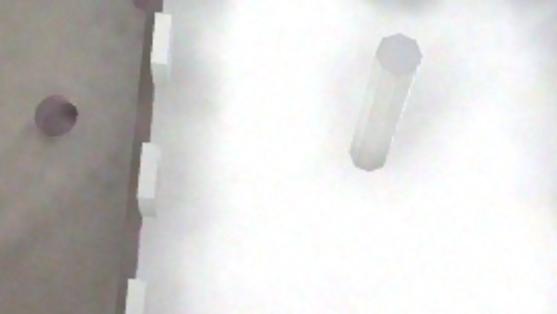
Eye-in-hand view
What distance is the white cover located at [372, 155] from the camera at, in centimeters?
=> 14.0 cm
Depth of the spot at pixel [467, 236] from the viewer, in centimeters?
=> 14.2 cm
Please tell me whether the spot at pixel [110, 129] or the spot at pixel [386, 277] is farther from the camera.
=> The spot at pixel [110, 129]
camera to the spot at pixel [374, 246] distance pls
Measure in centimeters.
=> 14.2 cm
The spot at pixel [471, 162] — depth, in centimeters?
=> 14.5 cm
